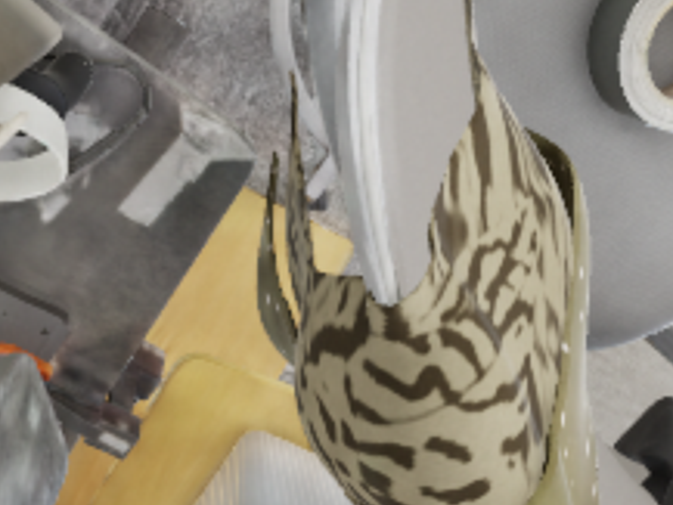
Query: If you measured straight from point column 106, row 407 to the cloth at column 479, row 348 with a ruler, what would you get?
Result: 38.6 centimeters.
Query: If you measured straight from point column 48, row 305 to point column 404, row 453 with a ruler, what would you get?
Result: 38.2 centimeters.
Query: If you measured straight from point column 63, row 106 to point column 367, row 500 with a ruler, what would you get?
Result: 28.5 centimeters.
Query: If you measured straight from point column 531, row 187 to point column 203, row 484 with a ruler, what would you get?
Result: 61.3 centimeters.
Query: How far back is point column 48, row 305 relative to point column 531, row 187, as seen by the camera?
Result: 28.6 centimeters.
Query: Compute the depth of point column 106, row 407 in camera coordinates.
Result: 52.1 centimeters.
